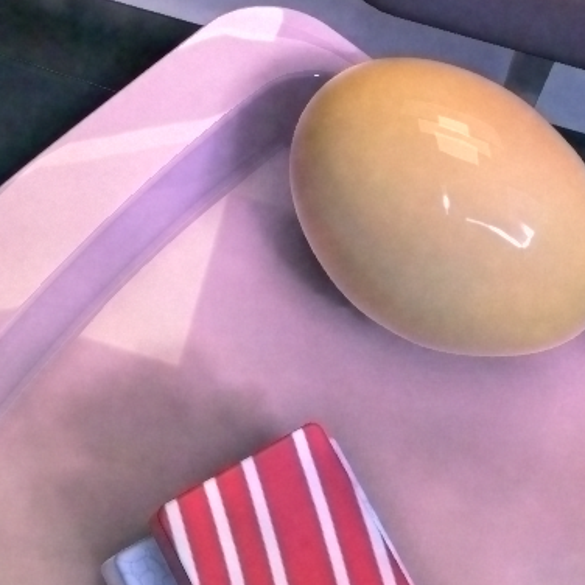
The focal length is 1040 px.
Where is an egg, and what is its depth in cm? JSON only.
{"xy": [399, 204], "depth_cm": 15.1}
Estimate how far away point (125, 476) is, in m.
0.164
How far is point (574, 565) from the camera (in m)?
0.175
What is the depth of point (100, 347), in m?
0.171
